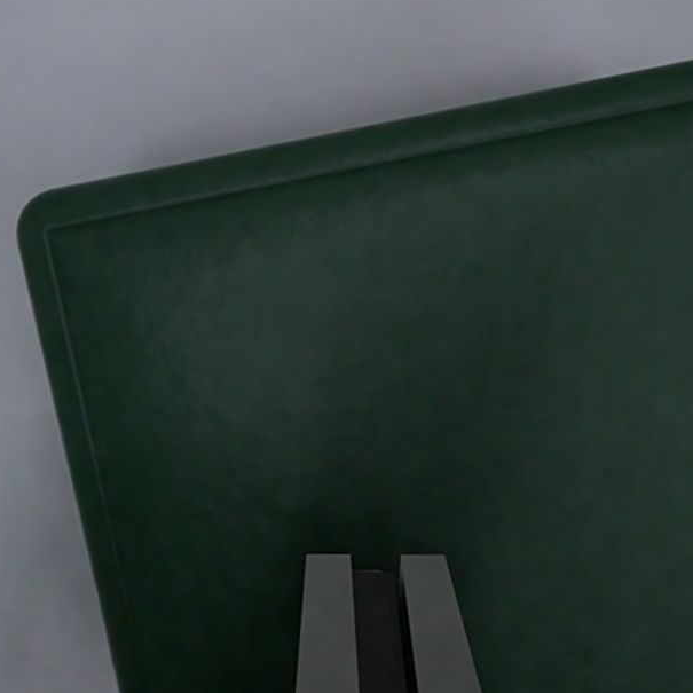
> the spot at x=544, y=85 or the spot at x=411, y=372 nearer to camera
the spot at x=411, y=372
> Roughly how much farther back than the spot at x=646, y=522 is the spot at x=270, y=12?
6.7 cm
> Which one's further back, the spot at x=75, y=654 or the spot at x=387, y=504?
the spot at x=75, y=654
> What depth would a depth sensor at the camera report for the spot at x=100, y=589?
14.7 cm
